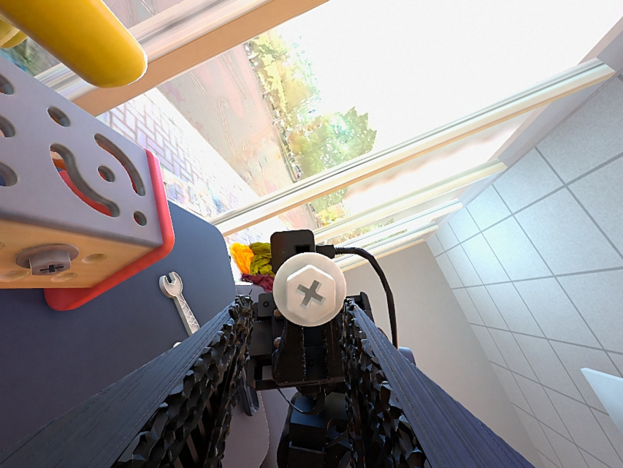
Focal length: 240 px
Query: Is the grey toy wrench at (176, 287) nearer than 600 mm to the camera or not? (yes/no)
Result: yes
Query: Is the white toy bolt at (306, 274) out past 200 mm from the camera? (yes/no)
Result: no
Query: closest to cam between the grey toy bolt at (37, 258) and the surface at (129, 437)?
Result: The closer one is the surface at (129, 437).
Query: Does the camera see the surface at (246, 308) from a shorter distance than the surface at (197, 463)? (yes/no)
Result: no
Query: So how far away from us is the surface at (52, 221) in this picture, in millimeters?
Result: It's roughly 158 mm from the lens.
Query: I'd like the distance from the camera to the surface at (197, 338). Measure in millimeters.
Result: It's 61 mm away.
